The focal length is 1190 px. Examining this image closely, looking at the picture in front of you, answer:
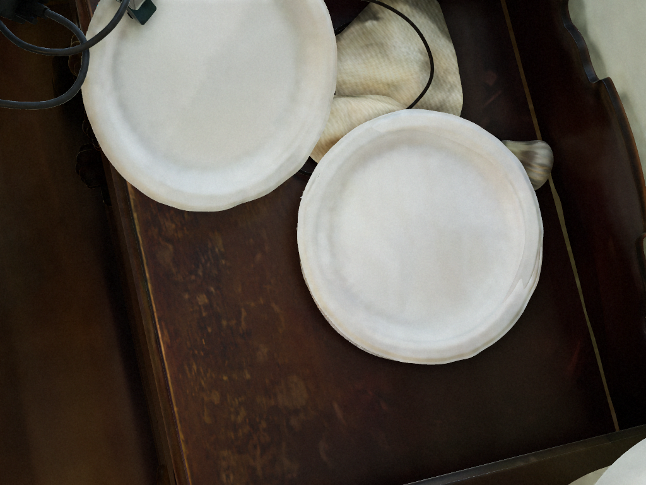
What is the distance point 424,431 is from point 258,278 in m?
0.23

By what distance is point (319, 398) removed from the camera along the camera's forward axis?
1199 mm

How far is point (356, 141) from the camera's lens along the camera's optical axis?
3.951 feet

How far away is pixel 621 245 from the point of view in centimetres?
119.0

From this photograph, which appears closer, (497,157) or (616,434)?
(616,434)

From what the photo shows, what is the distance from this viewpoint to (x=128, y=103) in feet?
3.59

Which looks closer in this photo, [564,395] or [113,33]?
[113,33]

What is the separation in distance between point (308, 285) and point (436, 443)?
0.21 m

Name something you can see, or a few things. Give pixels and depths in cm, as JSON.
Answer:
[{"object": "black cord", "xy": [431, 68], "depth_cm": 121.9}, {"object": "white plate", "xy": [509, 161], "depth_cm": 123.3}]

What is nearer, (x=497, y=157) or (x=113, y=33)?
(x=113, y=33)

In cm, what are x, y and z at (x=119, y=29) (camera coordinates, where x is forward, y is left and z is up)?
(107.3, 18.3, 19.1)

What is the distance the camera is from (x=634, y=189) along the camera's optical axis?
114.8cm

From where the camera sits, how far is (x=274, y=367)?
119.6 cm

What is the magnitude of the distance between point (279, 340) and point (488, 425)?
0.23 meters

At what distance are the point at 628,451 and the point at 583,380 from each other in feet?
1.49

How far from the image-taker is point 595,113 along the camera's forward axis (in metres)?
1.19

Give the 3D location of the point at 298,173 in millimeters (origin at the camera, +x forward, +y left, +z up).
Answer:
(1241, 26, 72)

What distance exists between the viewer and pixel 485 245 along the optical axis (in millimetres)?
1240
